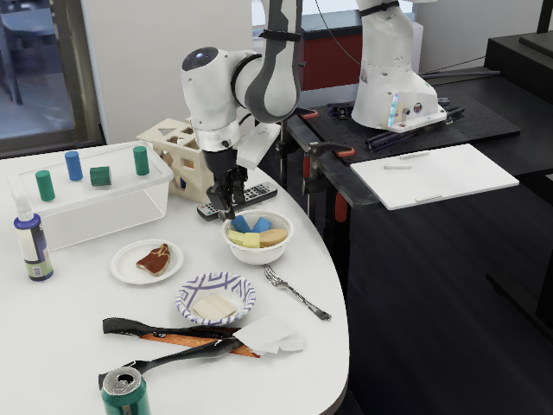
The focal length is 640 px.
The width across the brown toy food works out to 0.07 m.
